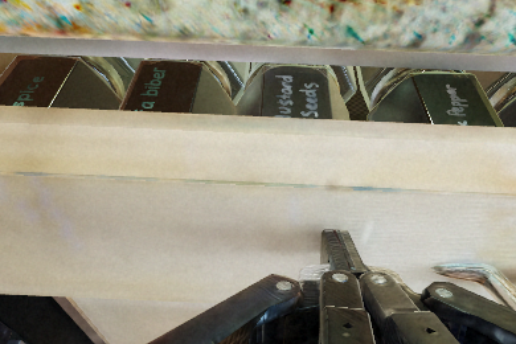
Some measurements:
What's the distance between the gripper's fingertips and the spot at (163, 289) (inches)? 4.0 in
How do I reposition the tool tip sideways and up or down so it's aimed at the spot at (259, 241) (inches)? 1.3 in to the left, then 0.1 in up
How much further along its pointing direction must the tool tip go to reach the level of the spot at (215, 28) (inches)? 0.3 in
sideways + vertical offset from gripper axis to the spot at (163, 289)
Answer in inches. 3.4 in to the left, then 1.6 in down
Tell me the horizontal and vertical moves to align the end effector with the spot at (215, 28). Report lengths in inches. 1.9 in to the left, then 3.5 in up
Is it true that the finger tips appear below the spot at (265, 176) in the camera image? yes
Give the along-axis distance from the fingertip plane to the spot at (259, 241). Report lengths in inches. 0.2 in
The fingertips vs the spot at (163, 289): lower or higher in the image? higher
